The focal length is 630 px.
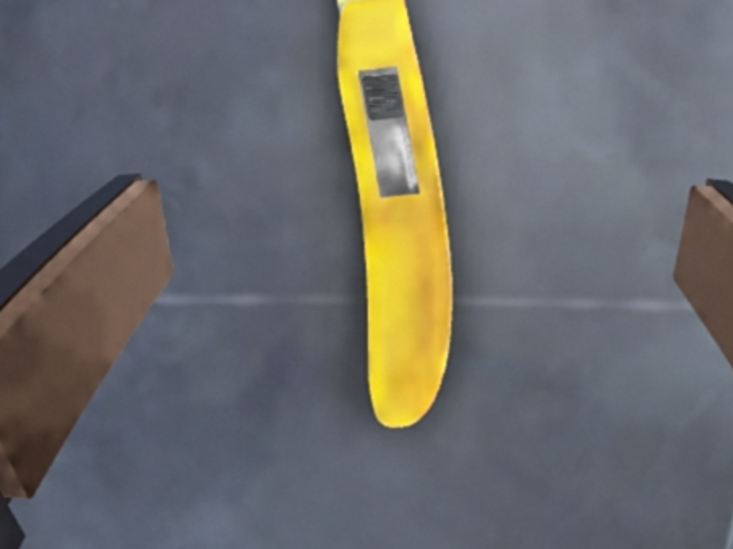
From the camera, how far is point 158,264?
8.6 centimetres

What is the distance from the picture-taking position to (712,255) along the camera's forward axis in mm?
72

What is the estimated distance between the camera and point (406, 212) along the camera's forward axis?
18.0 centimetres

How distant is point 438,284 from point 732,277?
0.117 m

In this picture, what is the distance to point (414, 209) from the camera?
0.180 meters

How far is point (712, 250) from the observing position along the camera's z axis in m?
0.072

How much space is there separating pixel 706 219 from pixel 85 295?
0.249 feet

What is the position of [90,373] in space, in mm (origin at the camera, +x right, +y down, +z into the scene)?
(-31, 10, 65)

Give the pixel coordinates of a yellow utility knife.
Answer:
(380, 33)

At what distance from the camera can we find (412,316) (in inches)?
7.23

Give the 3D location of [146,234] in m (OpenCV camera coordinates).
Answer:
(-0.029, -0.006, 0.082)

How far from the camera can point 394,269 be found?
18.3 centimetres

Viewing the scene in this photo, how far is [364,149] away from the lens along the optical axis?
17.9 centimetres

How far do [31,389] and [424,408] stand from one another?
146 millimetres
